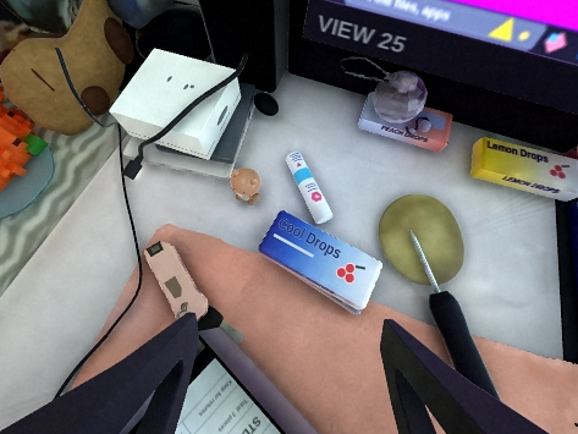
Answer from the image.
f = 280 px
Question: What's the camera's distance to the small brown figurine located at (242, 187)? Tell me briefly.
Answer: Depth: 229 millimeters.

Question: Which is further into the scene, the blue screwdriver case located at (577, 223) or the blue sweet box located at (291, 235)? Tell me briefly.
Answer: I'd go with the blue screwdriver case.

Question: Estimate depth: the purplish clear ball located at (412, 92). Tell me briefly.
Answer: Maybe 238 millimeters.

